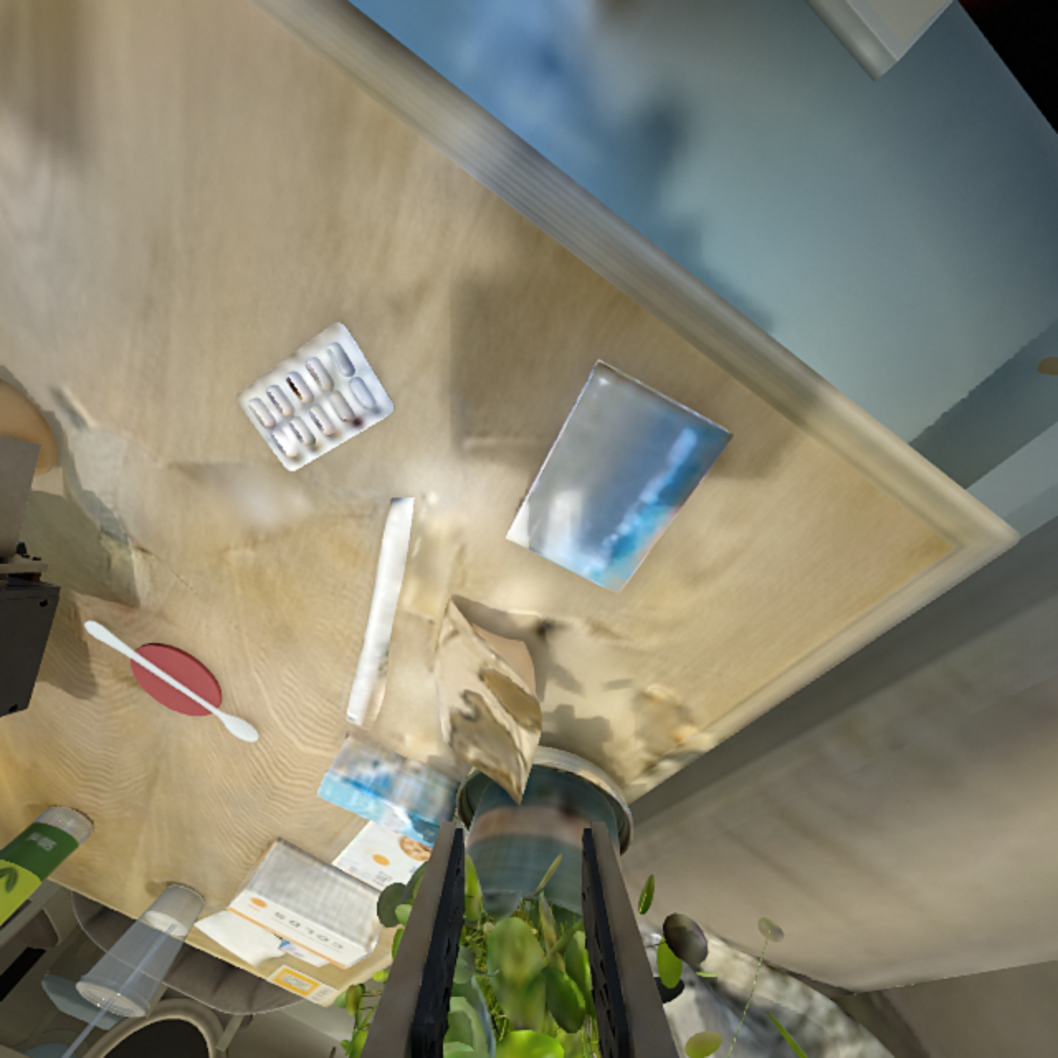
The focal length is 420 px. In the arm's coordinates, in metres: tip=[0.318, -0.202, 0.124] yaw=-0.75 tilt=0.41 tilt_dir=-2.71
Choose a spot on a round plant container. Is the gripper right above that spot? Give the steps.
Round plant container: at (599, 776)
Where the gripper would land: (570, 553)
Error right in the image ~ 0.032 m
Error up in the image ~ -0.199 m
Image right, in the arm's axes = (cos(yaw), sin(yaw)) = (cos(-0.75), sin(-0.75)) = (0.732, -0.682)
Image up, in the arm's axes = (-sin(yaw), cos(yaw)) = (0.682, 0.732)
Move = error right * image right + error up * image up = 0.032 * (0.732, -0.682) + (-0.199) * (0.682, 0.732) = (-0.112, -0.167) m
Target = tip + move = (0.318, -0.202) + (-0.112, -0.167) = (0.206, -0.369) m
Length of the move = sqrt((-0.112)**2 + (-0.167)**2) = 0.201 m
Lined up (within 0.02 m)? 0.201 >= 0.02, so no
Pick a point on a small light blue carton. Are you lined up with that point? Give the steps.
Small light blue carton: at (377, 777)
Where the gripper would land: (570, 553)
Error right in the image ~ -0.156 m
Error up in the image ~ -0.222 m
Image right, in the arm's axes = (cos(yaw), sin(yaw)) = (cos(-0.75), sin(-0.75)) = (0.732, -0.682)
Image up, in the arm's axes = (-sin(yaw), cos(yaw)) = (0.682, 0.732)
Move = error right * image right + error up * image up = -0.156 * (0.732, -0.682) + (-0.222) * (0.682, 0.732) = (-0.266, -0.056) m
Target = tip + move = (0.318, -0.202) + (-0.266, -0.056) = (0.052, -0.258) m
Length of the move = sqrt((-0.266)**2 + (-0.056)**2) = 0.272 m
Lined up (within 0.02 m)? 0.272 >= 0.02, so no
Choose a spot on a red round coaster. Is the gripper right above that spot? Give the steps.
Red round coaster: at (185, 670)
Where the gripper would land: (570, 553)
Error right in the image ~ -0.341 m
Error up in the image ~ -0.148 m
Image right, in the arm's axes = (cos(yaw), sin(yaw)) = (cos(-0.75), sin(-0.75)) = (0.732, -0.682)
Image up, in the arm's axes = (-sin(yaw), cos(yaw)) = (0.682, 0.732)
Move = error right * image right + error up * image up = -0.341 * (0.732, -0.682) + (-0.148) * (0.682, 0.732) = (-0.351, 0.124) m
Target = tip + move = (0.318, -0.202) + (-0.351, 0.124) = (-0.033, -0.078) m
Length of the move = sqrt((-0.351)**2 + 0.124**2) = 0.372 m
Lined up (within 0.02 m)? 0.372 >= 0.02, so no
